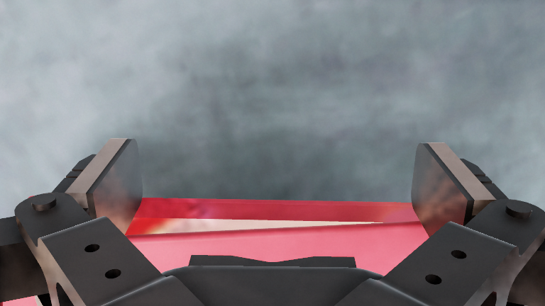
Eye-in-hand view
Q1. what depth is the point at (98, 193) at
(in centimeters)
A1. It's 12.0 cm away.

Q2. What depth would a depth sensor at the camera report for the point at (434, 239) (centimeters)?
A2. About 8.8 cm from the camera.

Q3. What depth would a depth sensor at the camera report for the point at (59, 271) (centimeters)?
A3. About 8.2 cm from the camera.

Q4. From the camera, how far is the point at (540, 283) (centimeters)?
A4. The camera is 10.5 cm from the point at (540, 283).

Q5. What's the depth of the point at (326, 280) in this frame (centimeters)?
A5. Depth: 8.7 cm.

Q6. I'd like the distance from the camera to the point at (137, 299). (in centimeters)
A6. The point at (137, 299) sits about 7.0 cm away.

